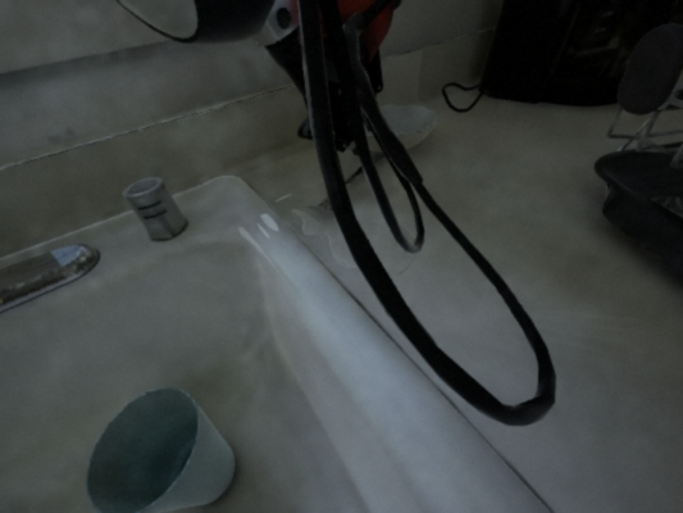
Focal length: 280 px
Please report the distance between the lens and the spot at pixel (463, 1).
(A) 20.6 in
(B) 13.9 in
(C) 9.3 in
A

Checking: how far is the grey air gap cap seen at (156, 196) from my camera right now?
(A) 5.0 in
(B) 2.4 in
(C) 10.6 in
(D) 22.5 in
C

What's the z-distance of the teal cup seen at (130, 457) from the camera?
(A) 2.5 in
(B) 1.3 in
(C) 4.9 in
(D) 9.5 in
D

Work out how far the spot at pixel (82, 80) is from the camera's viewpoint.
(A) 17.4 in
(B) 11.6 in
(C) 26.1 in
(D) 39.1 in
B

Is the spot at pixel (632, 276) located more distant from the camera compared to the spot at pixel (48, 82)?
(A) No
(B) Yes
A

